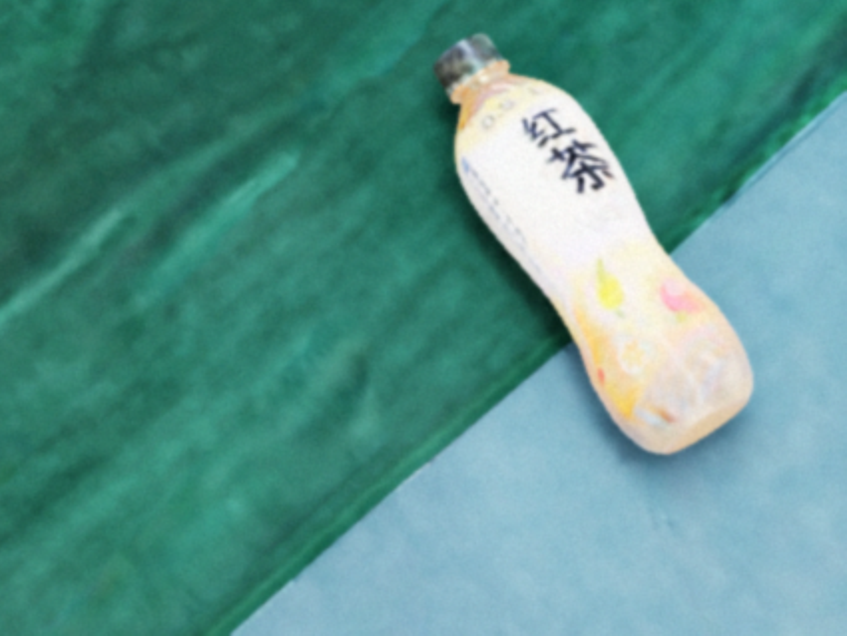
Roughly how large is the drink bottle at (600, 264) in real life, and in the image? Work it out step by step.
Actual size ≈ 19.0 cm
Opposite edges: (474, 75), (711, 431)
Size in pixels = √((711 - 474)² + (431 - 75)²) = 428 px
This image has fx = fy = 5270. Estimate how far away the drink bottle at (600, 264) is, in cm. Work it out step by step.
Depth = focal length × actual size / size in pixels = 5270 × 19.0 / 428 = 233.9 cm
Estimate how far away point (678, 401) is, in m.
2.297
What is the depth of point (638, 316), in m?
2.307
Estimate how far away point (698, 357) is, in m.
2.299
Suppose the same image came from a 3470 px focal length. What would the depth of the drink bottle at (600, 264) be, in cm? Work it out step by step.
Depth = focal length × actual size / size in pixels = 3470 × 19.0 / 428 = 154.0 cm
